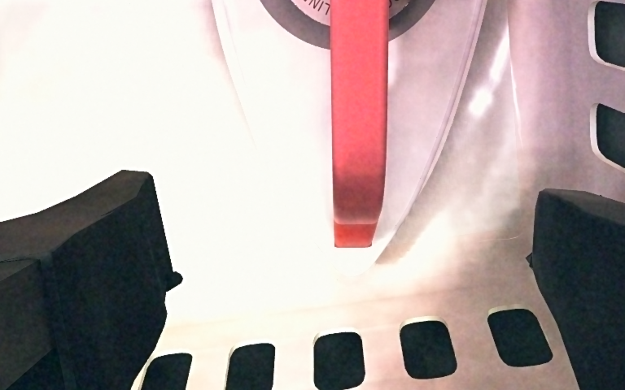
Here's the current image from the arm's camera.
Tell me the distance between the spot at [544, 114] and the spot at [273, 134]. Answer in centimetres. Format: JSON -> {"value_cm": 8.0}
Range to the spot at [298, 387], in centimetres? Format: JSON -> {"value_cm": 18.3}
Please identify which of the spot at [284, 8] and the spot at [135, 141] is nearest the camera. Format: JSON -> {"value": "spot at [284, 8]"}
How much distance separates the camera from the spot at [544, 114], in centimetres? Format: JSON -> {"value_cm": 19.5}
